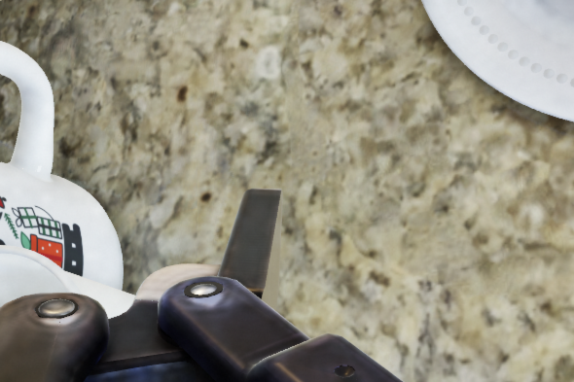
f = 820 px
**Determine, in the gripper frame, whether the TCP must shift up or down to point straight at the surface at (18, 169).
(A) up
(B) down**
B

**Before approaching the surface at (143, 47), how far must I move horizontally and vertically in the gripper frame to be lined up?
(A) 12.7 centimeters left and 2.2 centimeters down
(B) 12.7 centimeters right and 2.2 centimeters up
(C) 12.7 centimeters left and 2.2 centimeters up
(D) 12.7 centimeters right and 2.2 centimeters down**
A

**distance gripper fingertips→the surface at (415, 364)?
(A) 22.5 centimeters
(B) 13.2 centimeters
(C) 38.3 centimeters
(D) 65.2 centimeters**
B

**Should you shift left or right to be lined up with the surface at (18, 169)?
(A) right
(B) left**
B

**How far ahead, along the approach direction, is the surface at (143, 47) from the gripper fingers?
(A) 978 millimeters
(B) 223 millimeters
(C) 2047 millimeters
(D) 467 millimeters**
B

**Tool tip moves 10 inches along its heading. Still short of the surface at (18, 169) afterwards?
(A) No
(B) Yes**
A

